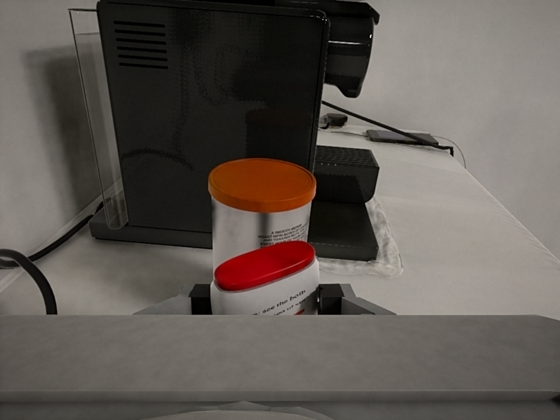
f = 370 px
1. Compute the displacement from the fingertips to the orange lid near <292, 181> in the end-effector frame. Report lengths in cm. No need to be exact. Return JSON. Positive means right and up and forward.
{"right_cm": 1, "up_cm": 4, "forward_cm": 10}
